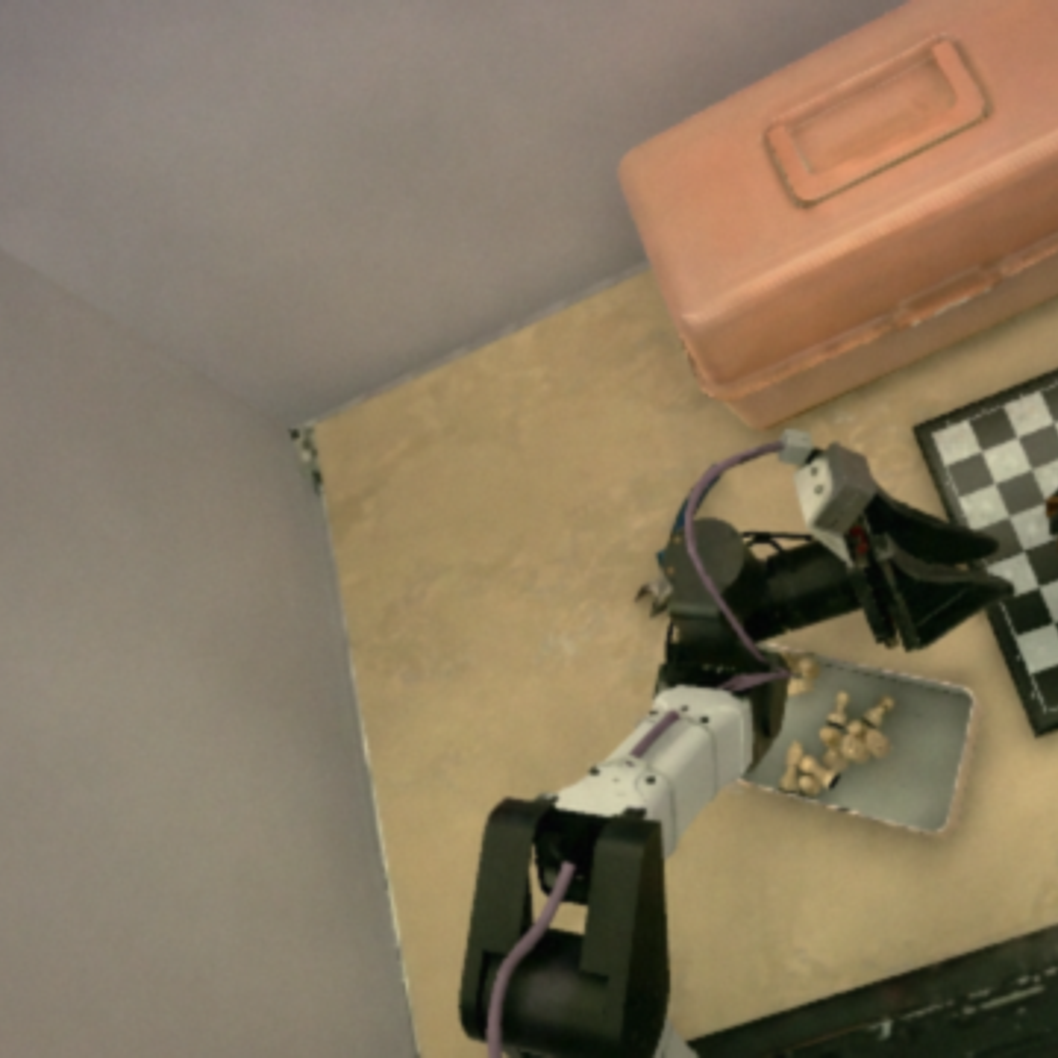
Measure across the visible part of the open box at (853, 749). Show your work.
True size: about 12.0 cm
Endpoints: (840, 811), (872, 667)
Size in pixels = sqrt((872 - 840)^2 + (811 - 667)^2) = 148 px
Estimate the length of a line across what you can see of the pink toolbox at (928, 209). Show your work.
True size: about 26.7 cm
Endpoints: (848, 35), (984, 328)
Size in pixels = sqrt((984 - 848)^2 + (328 - 35)^2) = 323 px
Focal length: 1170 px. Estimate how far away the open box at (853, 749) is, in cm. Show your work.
Depth = focal length * true size / size in pixels = 1170 * 12.0 / 148 = 94.9 cm
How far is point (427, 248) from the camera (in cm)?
110.2
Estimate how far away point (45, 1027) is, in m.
0.719
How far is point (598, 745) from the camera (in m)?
1.046
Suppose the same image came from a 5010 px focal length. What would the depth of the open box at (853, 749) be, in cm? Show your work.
Depth = focal length * true size / size in pixels = 5010 * 12.0 / 148 = 406.2 cm
